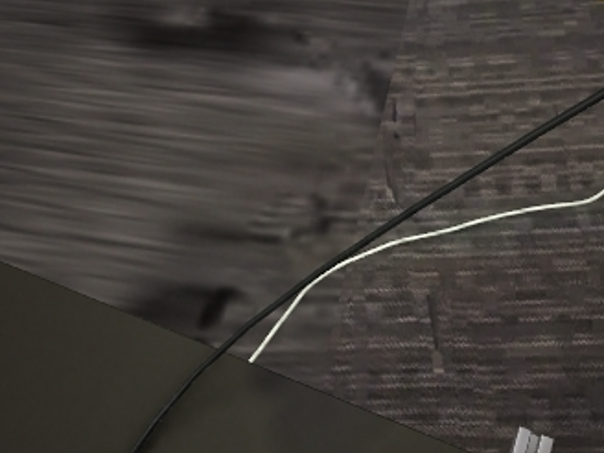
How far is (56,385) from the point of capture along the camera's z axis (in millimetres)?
576

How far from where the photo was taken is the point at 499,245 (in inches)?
58.20

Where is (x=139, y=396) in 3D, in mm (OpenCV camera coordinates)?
(-133, 140, 559)

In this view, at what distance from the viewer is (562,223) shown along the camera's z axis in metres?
1.479

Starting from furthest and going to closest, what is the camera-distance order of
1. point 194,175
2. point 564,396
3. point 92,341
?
point 194,175
point 564,396
point 92,341

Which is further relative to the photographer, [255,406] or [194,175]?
[194,175]

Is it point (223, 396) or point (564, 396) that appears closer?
point (223, 396)

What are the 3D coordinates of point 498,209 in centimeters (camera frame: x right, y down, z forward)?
(46.3, -4.1, 152.3)

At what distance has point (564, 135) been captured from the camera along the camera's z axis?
158.9cm

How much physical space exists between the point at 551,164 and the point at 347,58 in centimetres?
63.1

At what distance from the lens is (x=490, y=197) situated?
5.052 feet

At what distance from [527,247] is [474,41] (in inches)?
25.18

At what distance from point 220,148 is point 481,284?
753 millimetres

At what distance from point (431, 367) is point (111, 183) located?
0.931 m

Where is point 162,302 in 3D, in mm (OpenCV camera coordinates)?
(-316, 175, 1548)

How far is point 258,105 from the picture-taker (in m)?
1.780

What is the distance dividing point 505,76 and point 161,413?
144.6 cm

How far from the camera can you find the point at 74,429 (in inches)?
21.83

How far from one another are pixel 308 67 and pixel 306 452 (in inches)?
56.76

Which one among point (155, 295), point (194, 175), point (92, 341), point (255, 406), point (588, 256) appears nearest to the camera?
point (255, 406)

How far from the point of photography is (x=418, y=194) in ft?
5.169

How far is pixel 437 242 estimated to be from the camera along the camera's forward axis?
4.948ft

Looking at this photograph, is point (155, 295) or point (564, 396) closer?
point (564, 396)
